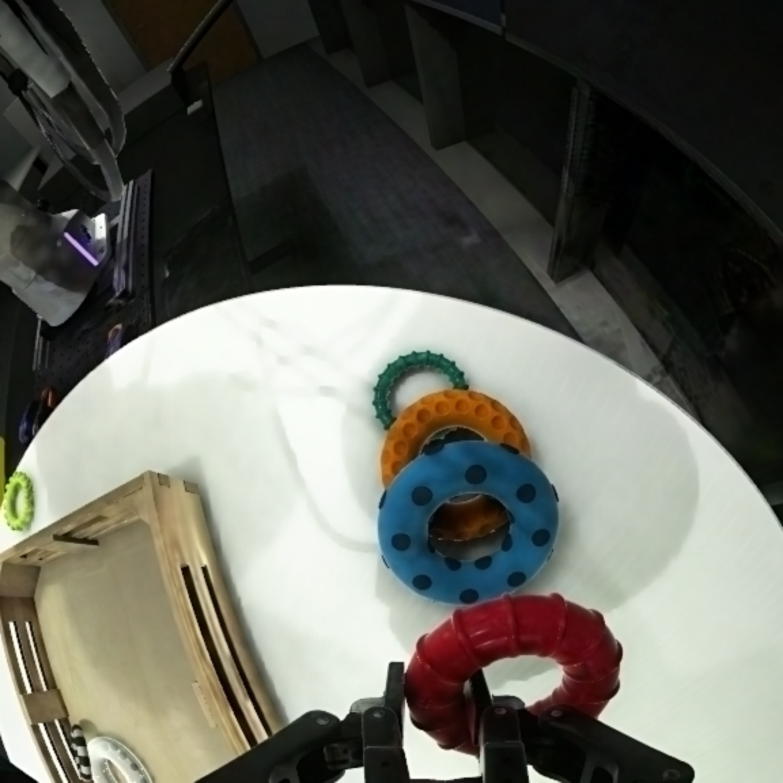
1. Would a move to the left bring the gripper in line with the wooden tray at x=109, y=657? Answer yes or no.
Yes
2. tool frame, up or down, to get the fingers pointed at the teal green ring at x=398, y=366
To aim directly at the teal green ring at x=398, y=366, the end effector must shift, in its own frame, up.
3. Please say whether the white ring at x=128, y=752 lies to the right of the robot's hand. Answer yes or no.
No
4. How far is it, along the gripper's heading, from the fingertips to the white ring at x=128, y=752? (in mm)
The white ring at x=128, y=752 is 54 millimetres ahead.
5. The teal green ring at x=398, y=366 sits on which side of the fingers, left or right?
Left.
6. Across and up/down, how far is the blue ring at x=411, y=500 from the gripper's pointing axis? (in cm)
You'd move 1.1 centimetres to the left and 7.8 centimetres up.
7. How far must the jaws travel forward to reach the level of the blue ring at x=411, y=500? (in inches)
Around 1.2 inches to go.
